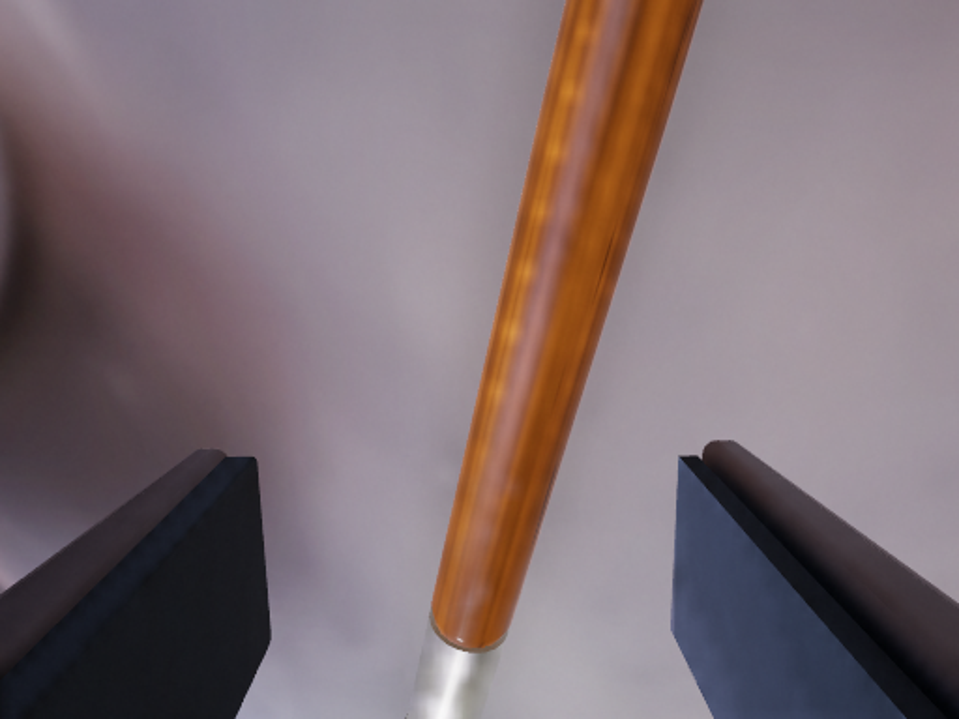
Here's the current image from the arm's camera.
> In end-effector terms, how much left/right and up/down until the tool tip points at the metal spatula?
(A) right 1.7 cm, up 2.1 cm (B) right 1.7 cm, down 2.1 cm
(A)
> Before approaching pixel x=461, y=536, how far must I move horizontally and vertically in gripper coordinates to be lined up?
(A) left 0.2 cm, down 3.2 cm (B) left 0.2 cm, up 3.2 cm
(A)
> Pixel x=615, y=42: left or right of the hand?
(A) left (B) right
(B)
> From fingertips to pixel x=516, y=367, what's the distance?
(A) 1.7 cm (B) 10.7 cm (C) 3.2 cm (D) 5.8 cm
(D)
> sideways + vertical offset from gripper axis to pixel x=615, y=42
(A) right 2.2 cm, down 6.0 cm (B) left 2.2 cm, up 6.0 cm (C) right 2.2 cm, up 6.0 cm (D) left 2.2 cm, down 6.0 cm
(C)
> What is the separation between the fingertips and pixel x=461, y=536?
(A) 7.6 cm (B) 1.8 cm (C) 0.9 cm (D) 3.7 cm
(A)
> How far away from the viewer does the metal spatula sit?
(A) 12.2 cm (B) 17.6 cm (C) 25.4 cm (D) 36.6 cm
(A)
